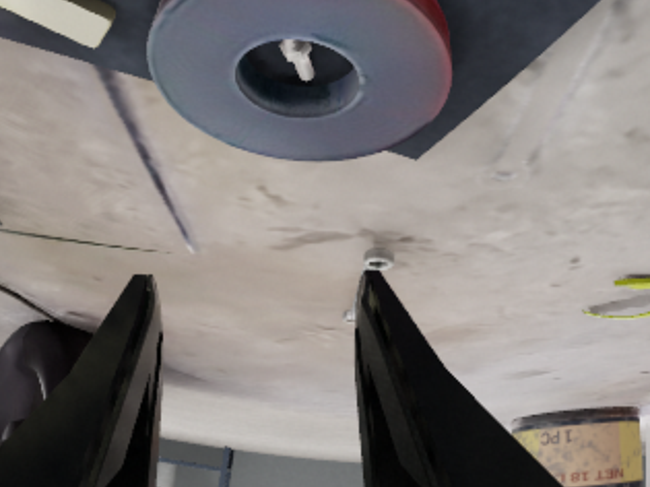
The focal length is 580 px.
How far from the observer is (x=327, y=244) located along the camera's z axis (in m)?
0.346

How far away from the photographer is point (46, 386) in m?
0.551

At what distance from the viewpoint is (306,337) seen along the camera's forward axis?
56.5cm

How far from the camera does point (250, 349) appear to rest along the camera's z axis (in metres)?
0.646

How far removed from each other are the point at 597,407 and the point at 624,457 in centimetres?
11.8

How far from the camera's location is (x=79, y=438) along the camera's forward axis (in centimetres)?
7.6

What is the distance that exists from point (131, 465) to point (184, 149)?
17.6 centimetres

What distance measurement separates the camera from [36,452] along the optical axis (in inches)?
2.84

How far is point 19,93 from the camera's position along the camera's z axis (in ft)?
0.737

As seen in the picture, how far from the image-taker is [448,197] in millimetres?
281

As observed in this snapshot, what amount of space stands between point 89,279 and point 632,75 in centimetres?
43.1

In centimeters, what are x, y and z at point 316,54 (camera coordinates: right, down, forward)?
(-0.2, -6.2, 18.4)

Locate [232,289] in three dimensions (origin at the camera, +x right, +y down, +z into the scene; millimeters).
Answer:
(-71, 36, 445)

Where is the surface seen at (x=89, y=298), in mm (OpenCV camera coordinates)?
(-223, 58, 528)

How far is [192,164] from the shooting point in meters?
0.269
